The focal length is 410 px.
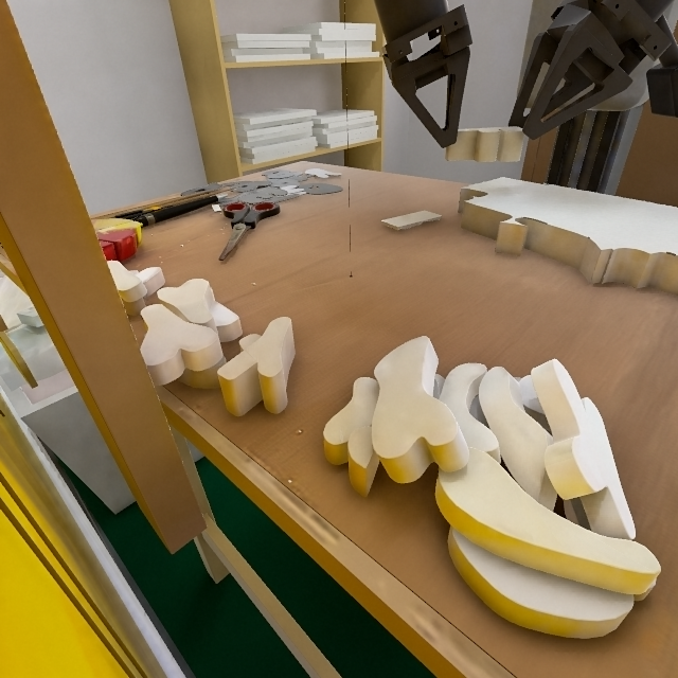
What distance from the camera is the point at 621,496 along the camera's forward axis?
0.139 metres

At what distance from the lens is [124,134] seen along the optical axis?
1778mm

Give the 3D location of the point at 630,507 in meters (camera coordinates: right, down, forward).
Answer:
(0.111, 0.064, 0.155)

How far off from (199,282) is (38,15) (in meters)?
1.891

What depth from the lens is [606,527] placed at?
13.0cm

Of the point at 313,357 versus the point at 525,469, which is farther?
the point at 313,357

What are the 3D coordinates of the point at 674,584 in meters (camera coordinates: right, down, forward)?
(0.109, 0.080, 0.132)

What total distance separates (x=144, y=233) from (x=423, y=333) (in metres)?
0.342

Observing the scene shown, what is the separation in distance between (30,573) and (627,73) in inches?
18.80

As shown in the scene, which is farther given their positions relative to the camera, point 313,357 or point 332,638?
point 332,638

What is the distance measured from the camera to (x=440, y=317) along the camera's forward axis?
27.6 centimetres

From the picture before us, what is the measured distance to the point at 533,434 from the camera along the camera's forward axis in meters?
0.153

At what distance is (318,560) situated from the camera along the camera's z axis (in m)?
0.158

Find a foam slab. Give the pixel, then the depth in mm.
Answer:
(598, 246), 296 mm

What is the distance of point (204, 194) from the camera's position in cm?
54.7

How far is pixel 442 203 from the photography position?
491 mm

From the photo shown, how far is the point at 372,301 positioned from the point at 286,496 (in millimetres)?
167
